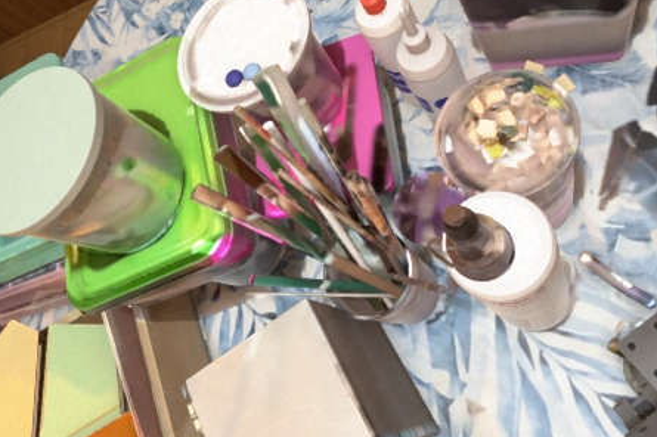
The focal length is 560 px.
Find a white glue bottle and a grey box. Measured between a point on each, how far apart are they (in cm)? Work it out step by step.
White glue bottle: at (479, 251), depth ~ 25.4 cm
Grey box: at (363, 403), depth ~ 34.0 cm
Gap across the image ~ 11.5 cm
Depth gap = 34.0 - 25.4 = 8.6 cm
Total distance = sqrt(gap across the image**2 + depth gap**2) = sqrt(11.5**2 + 8.6**2) = 14.4 cm
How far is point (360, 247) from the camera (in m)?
0.419
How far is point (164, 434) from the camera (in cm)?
45.0
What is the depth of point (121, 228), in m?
0.369
